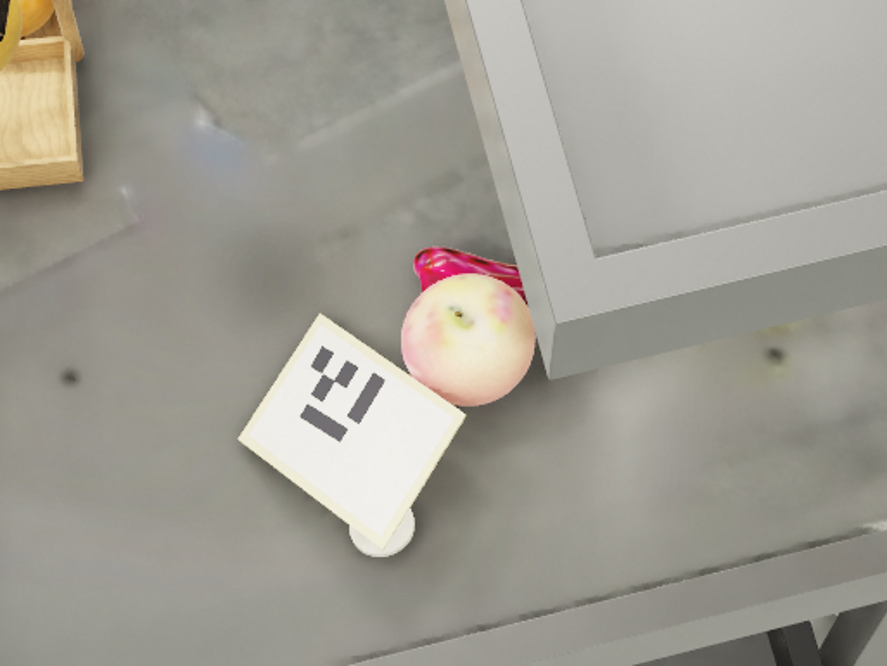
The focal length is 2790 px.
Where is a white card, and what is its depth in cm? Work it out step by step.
Position in the image: (332, 447)
Edge pixels: (315, 497), (402, 372)
Apparent size = √((402 - 315)² + (497 - 372)²) = 152 px
True size ≈ 9.7 cm
Depth = focal length × true size / apparent size = 2790 × 9.7 / 152 = 178.0 cm
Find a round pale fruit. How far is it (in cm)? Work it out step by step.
Position in the image: (471, 338)
Edge pixels: (415, 301), (525, 375)
Apparent size = √((525 - 415)² + (375 - 301)²) = 133 px
True size ≈ 8.3 cm
Depth = focal length × true size / apparent size = 2790 × 8.3 / 133 = 174.1 cm
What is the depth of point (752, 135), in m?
1.286
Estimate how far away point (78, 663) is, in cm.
171.2
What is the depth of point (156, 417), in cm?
177.7
